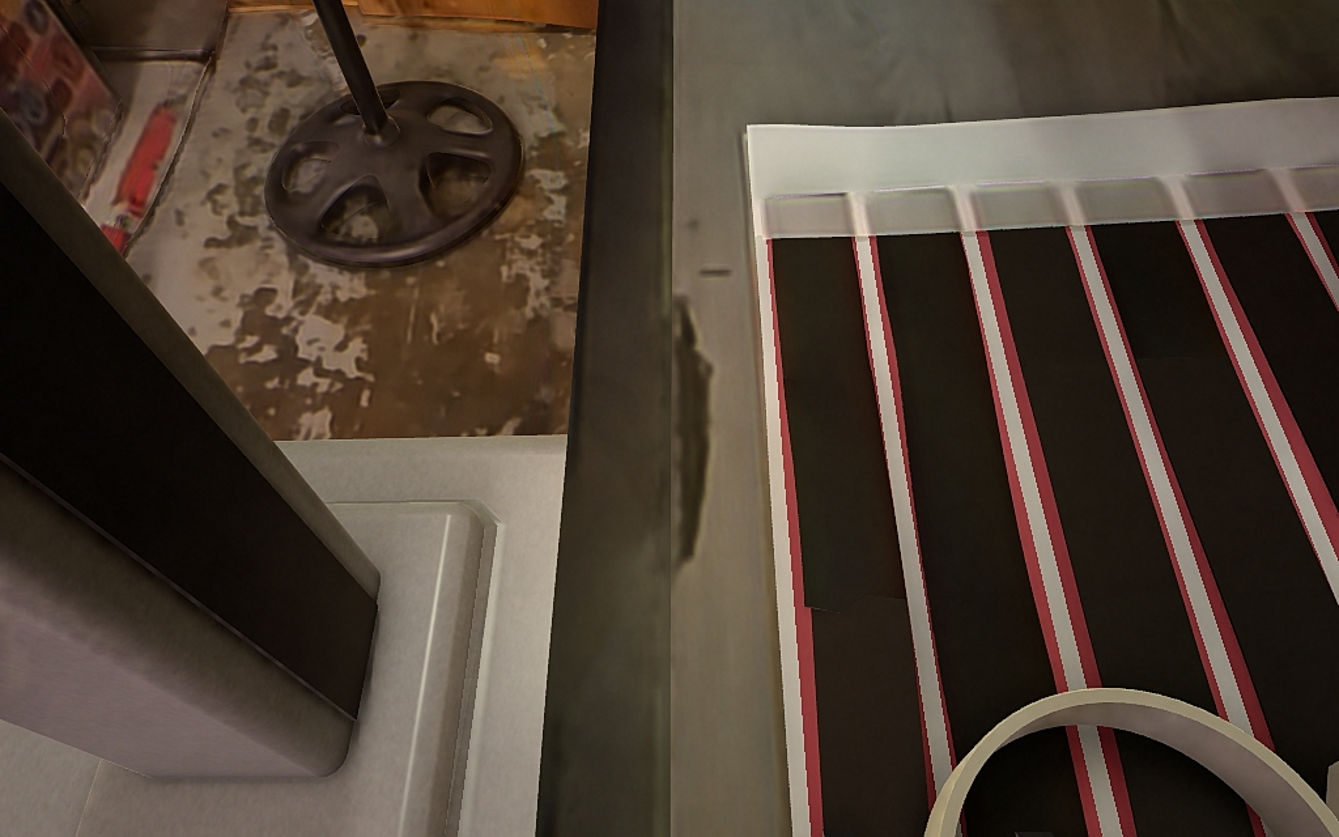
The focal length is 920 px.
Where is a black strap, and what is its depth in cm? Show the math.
Location: (946, 455)
Endpoints: (912, 501), (1009, 483)
Apparent span = √((1009 - 912)² + (501 - 483)²) = 99 px
Real span ≈ 2.7 cm
Distance from the camera = focal length × real span / apparent span = 920 × 2.7 / 99 = 25.1 cm
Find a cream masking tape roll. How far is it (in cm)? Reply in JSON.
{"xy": [1221, 739], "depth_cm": 19.4}
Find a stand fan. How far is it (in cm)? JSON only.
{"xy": [417, 153], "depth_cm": 146.6}
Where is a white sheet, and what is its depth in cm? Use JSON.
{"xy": [871, 198], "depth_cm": 31.0}
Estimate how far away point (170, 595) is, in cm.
46.5
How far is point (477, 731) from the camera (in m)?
0.720
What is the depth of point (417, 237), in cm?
140.9
